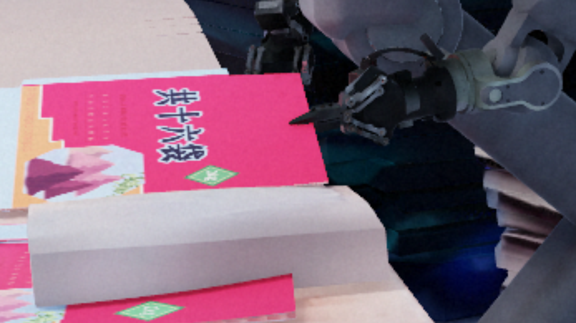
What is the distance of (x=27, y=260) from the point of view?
2003 millimetres

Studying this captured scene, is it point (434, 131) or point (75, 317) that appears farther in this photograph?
point (434, 131)

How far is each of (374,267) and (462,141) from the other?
95.67 inches

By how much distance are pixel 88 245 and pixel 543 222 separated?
1.99 m

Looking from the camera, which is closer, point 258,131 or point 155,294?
point 155,294

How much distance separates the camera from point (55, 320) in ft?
5.81

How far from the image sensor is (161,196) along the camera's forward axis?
197.9cm

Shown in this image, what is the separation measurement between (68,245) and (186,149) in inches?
20.92

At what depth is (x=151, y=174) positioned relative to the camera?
228.8 centimetres

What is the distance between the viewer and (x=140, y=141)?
2378 millimetres

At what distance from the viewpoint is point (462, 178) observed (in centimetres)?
430.6

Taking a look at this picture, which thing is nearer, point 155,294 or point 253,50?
point 155,294

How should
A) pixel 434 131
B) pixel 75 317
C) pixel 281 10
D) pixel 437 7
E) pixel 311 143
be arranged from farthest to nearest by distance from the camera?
1. pixel 434 131
2. pixel 281 10
3. pixel 437 7
4. pixel 311 143
5. pixel 75 317

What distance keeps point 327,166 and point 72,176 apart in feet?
6.76

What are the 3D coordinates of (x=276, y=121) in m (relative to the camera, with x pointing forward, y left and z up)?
(2.419, 0.013, 0.046)

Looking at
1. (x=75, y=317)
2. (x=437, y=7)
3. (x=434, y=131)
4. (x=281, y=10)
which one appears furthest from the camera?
(x=434, y=131)

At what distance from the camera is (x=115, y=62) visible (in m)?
3.02

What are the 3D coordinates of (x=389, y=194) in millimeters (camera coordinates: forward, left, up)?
(4390, -212, -69)

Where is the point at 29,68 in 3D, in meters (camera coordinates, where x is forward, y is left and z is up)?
(3.018, 0.371, 0.133)

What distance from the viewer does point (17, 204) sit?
2231 mm

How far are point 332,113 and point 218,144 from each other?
145 mm

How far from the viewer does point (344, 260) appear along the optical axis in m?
1.85

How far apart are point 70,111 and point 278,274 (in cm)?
69.3
